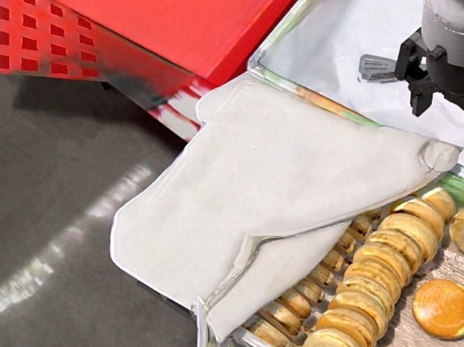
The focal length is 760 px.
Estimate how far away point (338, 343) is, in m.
1.171
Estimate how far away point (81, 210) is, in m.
2.381
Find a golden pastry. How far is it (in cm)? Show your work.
Location: (403, 270)
Opposite edges: (358, 248), (410, 275)
Size in the image = √((410 - 358)² + (275 - 248)²) = 59 px
Real size ≈ 9.1 cm
Depth = focal length × real size / size in the image = 760 × 9.1 / 59 = 117.2 cm
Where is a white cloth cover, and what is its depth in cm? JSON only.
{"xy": [243, 241], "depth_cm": 123.2}
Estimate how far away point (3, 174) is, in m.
2.500
